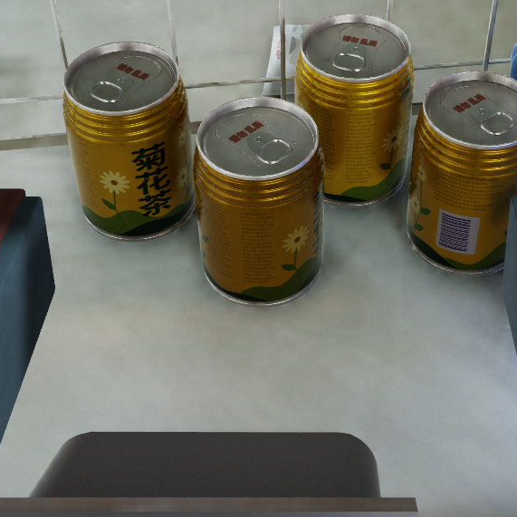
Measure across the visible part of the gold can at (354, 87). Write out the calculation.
True size ~ 10.7 cm
Opposite edges: (354, 13), (354, 208)
Size in the image = 208 - 13 = 195 px
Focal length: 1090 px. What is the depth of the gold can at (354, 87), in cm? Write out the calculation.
Distance from the camera = focal length * true size / size in the image = 1090 * 10.7 / 195 = 59.8 cm
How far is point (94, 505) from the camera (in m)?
0.064
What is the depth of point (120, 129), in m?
0.534
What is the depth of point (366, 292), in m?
0.563
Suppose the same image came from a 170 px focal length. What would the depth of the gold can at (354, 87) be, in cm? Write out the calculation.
Distance from the camera = focal length * true size / size in the image = 170 * 10.7 / 195 = 9.3 cm
